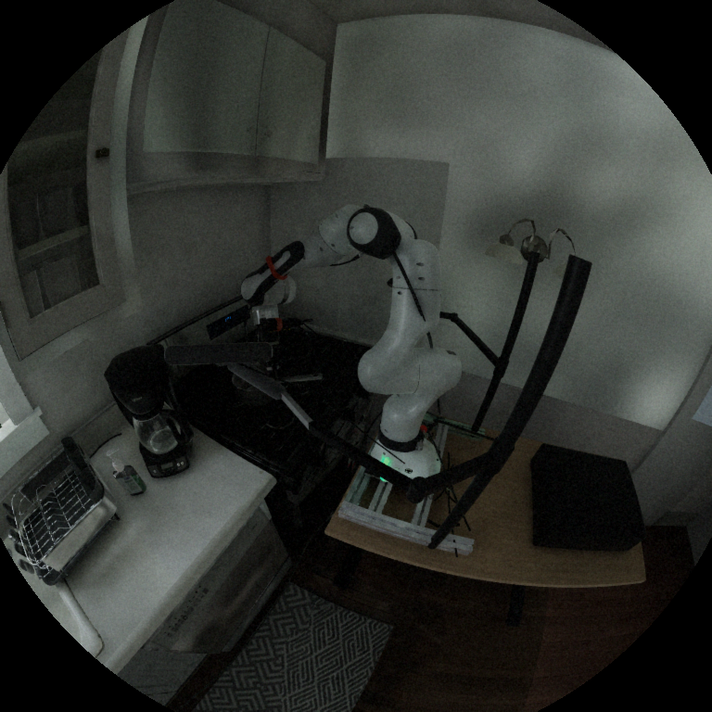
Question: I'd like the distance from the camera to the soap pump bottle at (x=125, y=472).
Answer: That's 20 inches.

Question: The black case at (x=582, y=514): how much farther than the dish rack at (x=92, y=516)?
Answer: The black case at (x=582, y=514) is farther by 6 inches.

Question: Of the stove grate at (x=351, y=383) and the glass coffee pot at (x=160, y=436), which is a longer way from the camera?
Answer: That's the stove grate.

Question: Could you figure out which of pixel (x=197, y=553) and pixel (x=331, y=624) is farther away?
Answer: I'd go with pixel (x=331, y=624).

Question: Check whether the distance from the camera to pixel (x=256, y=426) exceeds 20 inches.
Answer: yes

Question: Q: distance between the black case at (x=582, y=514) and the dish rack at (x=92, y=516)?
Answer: Around 53 inches, point to point.

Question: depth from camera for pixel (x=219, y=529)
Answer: Somewhere near 21 inches.

